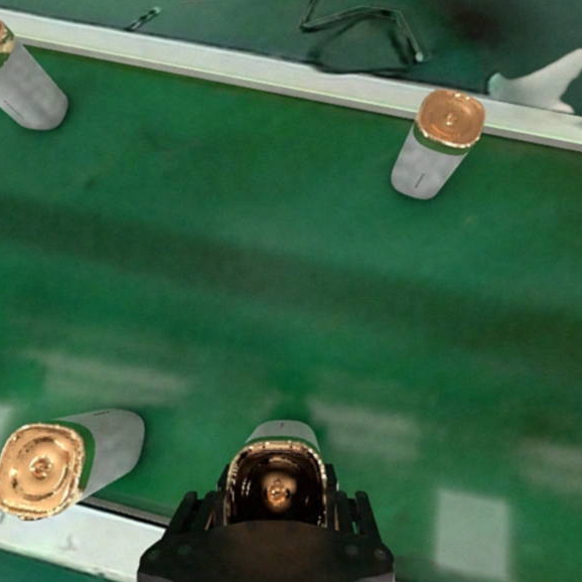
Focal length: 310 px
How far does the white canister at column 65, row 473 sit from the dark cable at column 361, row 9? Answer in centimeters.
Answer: 50.2 cm.
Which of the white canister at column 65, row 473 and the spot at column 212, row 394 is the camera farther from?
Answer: The spot at column 212, row 394.
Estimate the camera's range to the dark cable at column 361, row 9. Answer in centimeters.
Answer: 35.0 cm.
